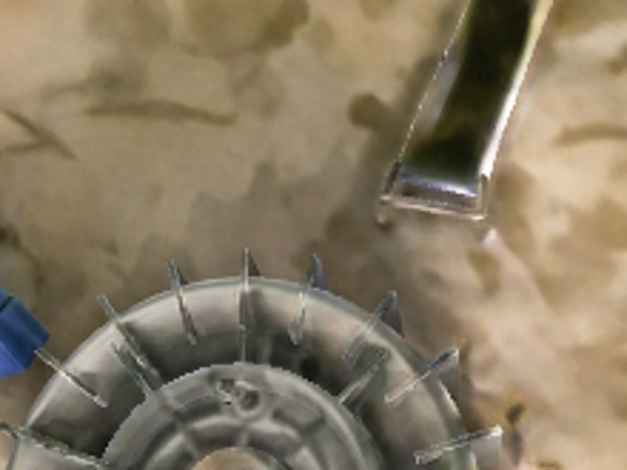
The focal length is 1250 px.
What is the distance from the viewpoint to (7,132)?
0.422 metres

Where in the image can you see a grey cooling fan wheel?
(249, 462)

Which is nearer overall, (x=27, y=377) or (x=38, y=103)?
(x=27, y=377)

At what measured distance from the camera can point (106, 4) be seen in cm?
43.5

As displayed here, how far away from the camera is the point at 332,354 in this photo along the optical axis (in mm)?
350

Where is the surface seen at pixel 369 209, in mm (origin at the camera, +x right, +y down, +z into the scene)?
(18, -8, 405)

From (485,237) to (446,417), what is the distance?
3.26 inches

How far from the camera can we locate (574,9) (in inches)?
16.59

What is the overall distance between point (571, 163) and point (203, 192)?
0.119m

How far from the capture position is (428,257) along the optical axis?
397mm

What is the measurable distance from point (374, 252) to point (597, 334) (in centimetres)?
7.3

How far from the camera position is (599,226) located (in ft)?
1.290

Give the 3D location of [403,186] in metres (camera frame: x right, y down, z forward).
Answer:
(0.029, -0.016, 0.406)

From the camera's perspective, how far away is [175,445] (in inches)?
13.60

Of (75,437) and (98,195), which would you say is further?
(98,195)

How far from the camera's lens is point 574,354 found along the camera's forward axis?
38.0 centimetres

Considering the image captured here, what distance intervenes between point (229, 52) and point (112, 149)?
52mm

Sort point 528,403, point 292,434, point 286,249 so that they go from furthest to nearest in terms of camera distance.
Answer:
point 286,249 > point 528,403 > point 292,434
